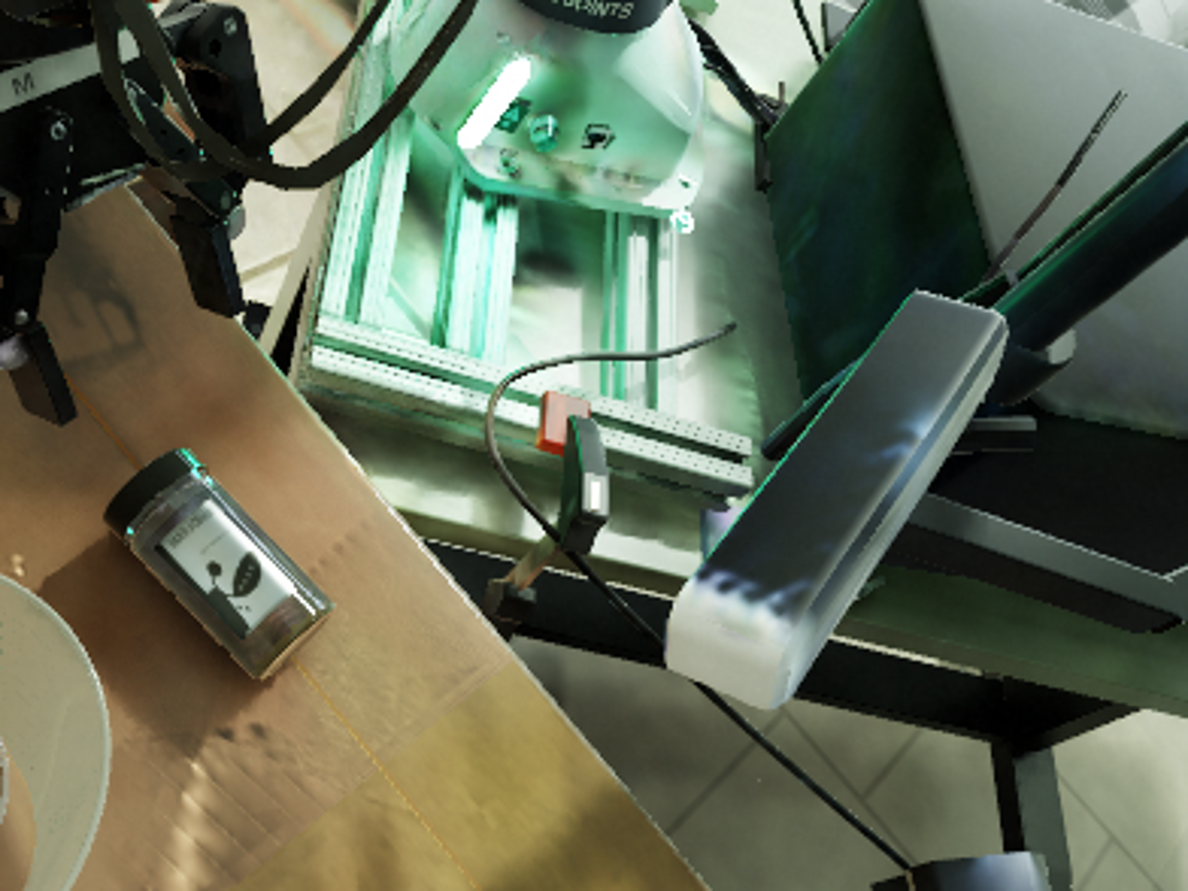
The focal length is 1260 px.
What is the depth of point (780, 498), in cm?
35.1
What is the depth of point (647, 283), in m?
0.826
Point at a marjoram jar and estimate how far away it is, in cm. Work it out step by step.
Position in the image: (253, 601)
Opposite edges: (136, 475), (301, 648)
Size in the image = sqrt((301 - 136)^2 + (648 - 475)^2) = 239 px
Actual size: about 9.5 cm
Depth = focal length * actual size / size in the image = 1260 * 9.5 / 239 = 50.1 cm
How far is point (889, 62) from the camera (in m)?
0.824
